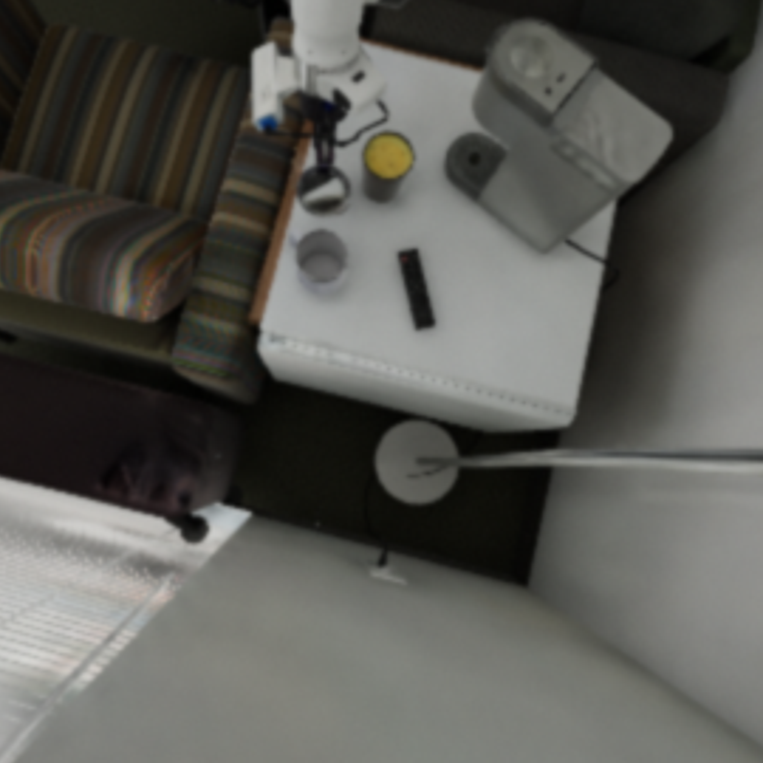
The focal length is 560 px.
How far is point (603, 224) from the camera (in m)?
1.07
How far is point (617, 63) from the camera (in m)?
1.17
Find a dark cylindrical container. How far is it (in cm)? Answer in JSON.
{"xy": [374, 182], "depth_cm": 98.6}
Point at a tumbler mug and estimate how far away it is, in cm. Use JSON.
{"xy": [317, 272], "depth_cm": 103.8}
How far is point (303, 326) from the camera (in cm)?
103.3
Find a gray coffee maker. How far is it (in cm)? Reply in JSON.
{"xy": [589, 122], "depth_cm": 77.7}
